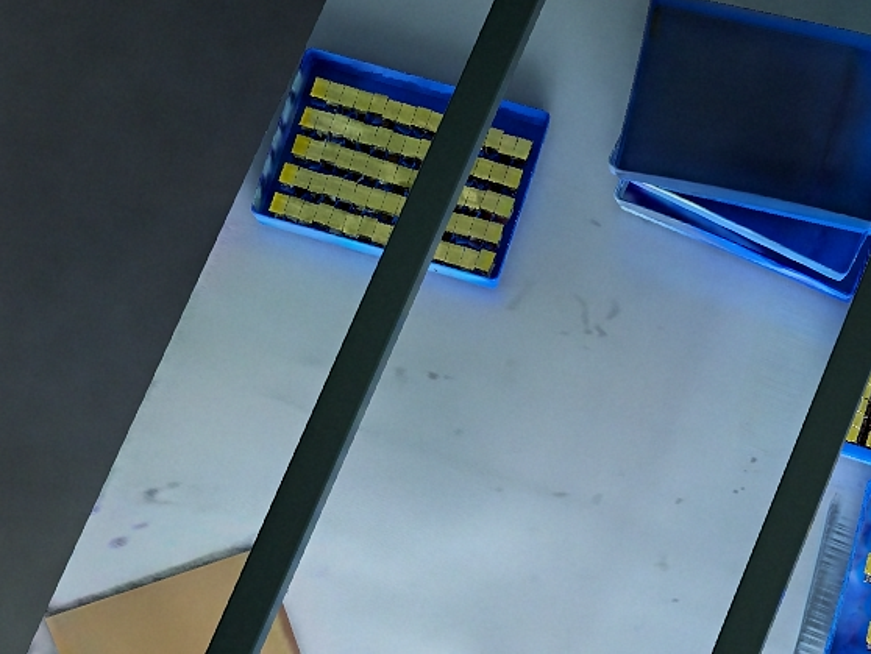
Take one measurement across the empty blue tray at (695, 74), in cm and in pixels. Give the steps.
True span ≈ 23.2 cm
Opposite edges: (742, 202), (781, 15)
Span in pixels = sqrt((781 - 742)^2 + (202 - 15)^2) = 191 px
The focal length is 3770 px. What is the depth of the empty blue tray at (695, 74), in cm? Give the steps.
Distance = focal length * true span / span in pixels = 3770 * 23.2 / 191 = 457.9 cm
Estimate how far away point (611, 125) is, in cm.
462.4
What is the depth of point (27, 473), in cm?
525.0
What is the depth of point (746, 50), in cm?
446.7
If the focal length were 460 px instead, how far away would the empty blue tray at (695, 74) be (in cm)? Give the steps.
Distance = focal length * true span / span in pixels = 460 * 23.2 / 191 = 55.9 cm
